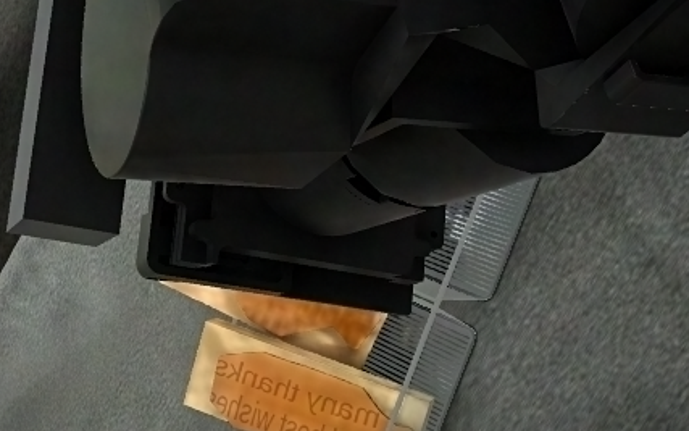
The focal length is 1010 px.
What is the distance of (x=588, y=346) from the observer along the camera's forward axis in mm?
520

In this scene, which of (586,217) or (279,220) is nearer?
(279,220)

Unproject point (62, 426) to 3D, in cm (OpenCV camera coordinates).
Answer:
(-21.7, 16.2, 76.4)

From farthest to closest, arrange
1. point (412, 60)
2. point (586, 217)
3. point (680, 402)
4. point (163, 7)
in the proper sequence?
point (586, 217) > point (680, 402) > point (412, 60) > point (163, 7)

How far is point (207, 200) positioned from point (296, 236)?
3.0 cm

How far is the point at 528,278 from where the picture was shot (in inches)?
21.68

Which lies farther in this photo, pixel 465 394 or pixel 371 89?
pixel 465 394

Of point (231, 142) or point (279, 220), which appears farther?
point (279, 220)

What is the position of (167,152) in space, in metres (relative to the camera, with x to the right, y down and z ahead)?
(-0.036, -0.013, 0.206)

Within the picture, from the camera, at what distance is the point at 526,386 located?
0.535 m

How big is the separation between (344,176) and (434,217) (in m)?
0.084

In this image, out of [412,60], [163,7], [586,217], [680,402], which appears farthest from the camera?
[586,217]

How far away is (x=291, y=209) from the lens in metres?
0.310

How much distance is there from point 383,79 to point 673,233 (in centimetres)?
34.1

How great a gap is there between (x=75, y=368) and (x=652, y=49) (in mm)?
657

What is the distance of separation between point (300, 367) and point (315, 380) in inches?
0.42

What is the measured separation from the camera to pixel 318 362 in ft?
1.829

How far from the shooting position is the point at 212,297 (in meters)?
0.578

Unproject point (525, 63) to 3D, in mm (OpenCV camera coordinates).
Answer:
(36, -31, 208)

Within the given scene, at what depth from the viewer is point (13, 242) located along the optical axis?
2155 mm

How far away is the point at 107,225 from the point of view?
0.260 metres

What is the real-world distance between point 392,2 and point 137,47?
0.051 metres

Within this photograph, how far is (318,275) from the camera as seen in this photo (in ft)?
1.143
